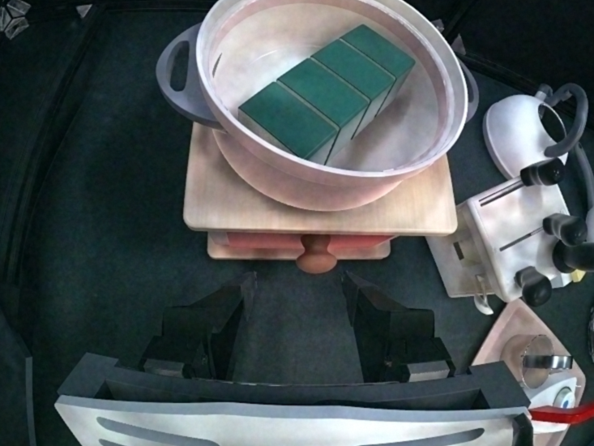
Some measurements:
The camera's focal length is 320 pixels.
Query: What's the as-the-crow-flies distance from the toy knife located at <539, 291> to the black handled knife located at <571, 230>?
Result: 3.6 cm
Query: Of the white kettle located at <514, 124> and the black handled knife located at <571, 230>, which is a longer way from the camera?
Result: the white kettle
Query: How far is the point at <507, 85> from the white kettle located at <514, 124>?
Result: 14.4 cm
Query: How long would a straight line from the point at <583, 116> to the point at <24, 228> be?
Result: 55.5 cm
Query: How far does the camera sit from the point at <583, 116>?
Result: 21.9 cm
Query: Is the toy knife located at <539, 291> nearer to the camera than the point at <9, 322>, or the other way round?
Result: the toy knife located at <539, 291>
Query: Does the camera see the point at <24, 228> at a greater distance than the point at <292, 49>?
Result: yes
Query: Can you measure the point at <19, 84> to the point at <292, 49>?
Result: 34.4 cm
